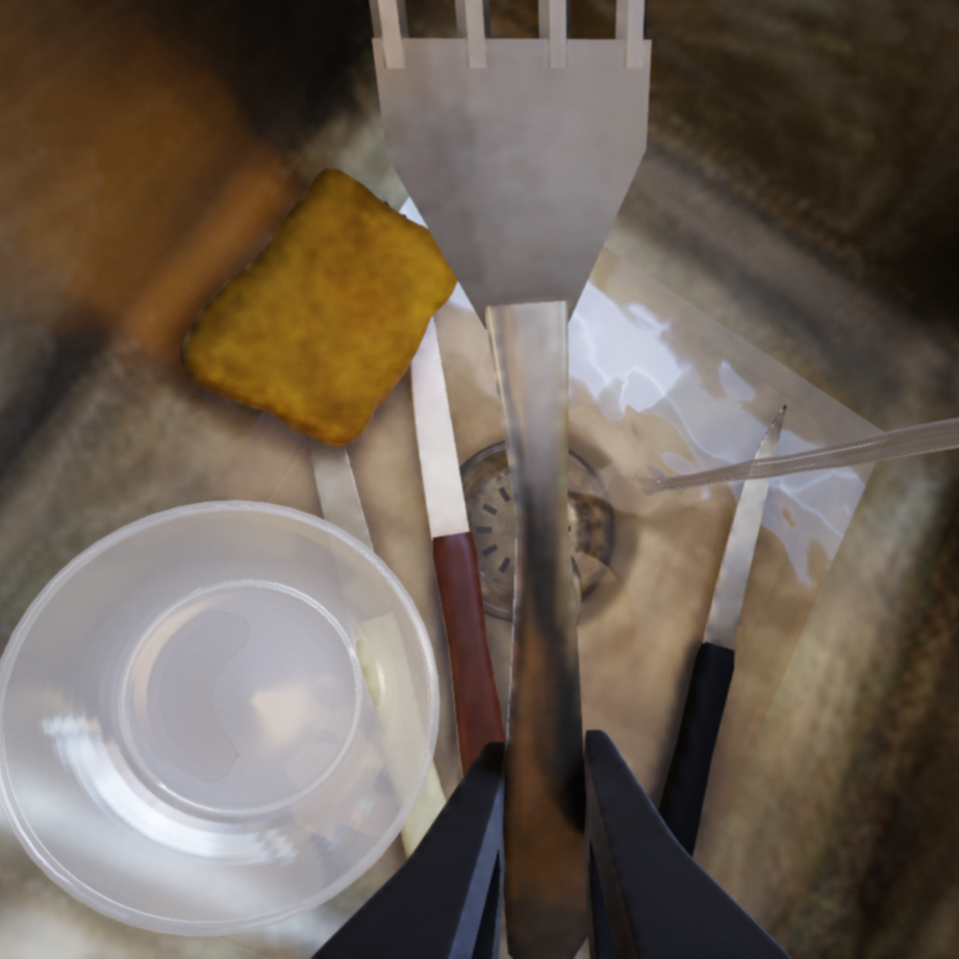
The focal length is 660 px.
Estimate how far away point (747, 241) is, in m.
0.28
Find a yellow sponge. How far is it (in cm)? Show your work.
Location: (342, 350)
Opposite edges: (256, 409), (393, 208)
Span in the image = √((393 - 256)² + (409 - 208)²) = 243 px
Physical span ≈ 8.1 cm
Depth = focal length · physical span / span in the image = 660 · 8.1 / 243 = 22.0 cm
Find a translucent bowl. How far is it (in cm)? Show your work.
Location: (244, 803)
Opposite edges: (213, 502), (213, 935)
Span in the image = 935 - 502 = 433 px
Physical span ≈ 12.8 cm
Depth = focal length · physical span / span in the image = 660 · 12.8 / 433 = 19.5 cm
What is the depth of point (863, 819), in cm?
24.5
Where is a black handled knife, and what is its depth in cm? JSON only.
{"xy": [702, 724], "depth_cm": 25.0}
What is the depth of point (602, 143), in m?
0.06
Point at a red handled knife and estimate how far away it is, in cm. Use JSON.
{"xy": [469, 655], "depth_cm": 23.2}
